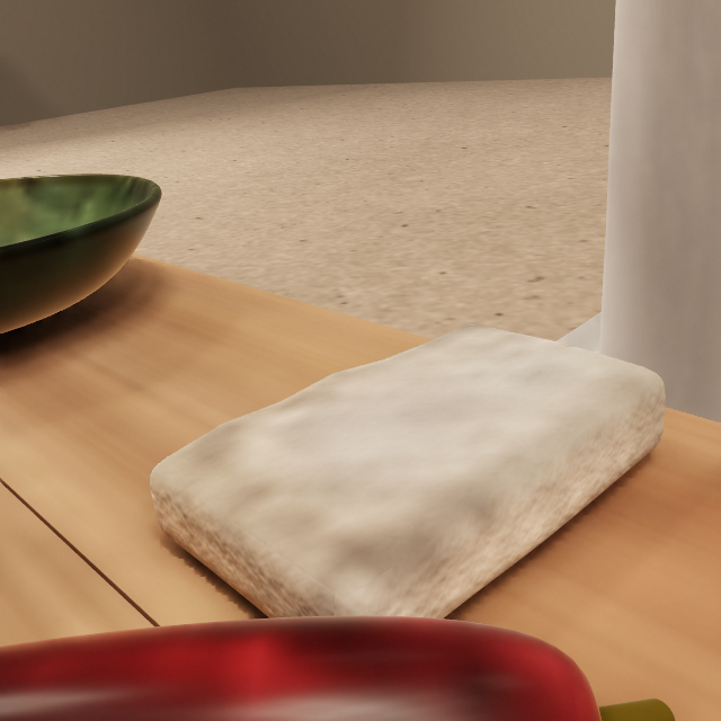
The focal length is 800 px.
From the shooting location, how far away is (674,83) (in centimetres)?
41.0

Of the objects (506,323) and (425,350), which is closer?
(425,350)

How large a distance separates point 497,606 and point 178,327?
0.202 metres

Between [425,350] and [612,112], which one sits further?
[612,112]

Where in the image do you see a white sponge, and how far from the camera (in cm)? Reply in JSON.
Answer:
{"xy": [376, 473], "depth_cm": 15.9}

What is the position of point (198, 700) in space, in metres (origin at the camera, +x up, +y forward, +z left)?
(-0.038, 0.088, 0.018)

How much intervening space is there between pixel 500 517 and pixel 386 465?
2.5cm

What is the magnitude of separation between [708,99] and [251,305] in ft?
0.830

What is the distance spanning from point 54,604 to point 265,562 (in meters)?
0.055

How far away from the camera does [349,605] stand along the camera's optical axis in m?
0.129

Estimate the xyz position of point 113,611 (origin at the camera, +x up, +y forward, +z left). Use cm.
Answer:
(-5.1, 16.4, 5.1)

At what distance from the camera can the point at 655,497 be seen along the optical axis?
0.600 feet

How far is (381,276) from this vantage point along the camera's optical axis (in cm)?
185.6

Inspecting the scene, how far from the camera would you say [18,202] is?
0.417 meters

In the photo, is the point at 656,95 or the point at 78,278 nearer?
the point at 78,278

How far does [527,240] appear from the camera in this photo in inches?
79.54

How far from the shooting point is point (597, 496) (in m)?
0.179

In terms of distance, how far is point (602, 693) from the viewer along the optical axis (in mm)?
133
